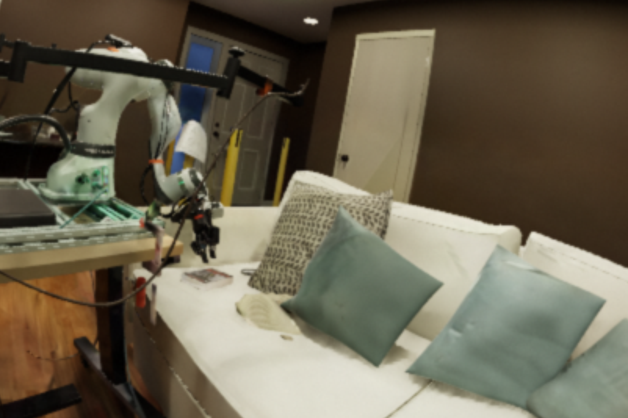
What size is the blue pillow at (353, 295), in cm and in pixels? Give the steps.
True size ≈ 29.2 cm
Edges: (325, 333), (390, 247)
Size in the image = √((390 − 325)² + (333 − 247)²) = 108 px
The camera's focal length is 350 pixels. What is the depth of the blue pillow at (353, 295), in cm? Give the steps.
Distance from the camera = focal length × true size ÷ size in the image = 350 × 29.2 ÷ 108 = 94.6 cm
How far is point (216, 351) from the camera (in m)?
0.74
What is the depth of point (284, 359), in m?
0.76
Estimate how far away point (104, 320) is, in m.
0.89
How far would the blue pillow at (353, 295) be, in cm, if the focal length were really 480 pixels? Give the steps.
Distance from the camera = focal length × true size ÷ size in the image = 480 × 29.2 ÷ 108 = 129.8 cm
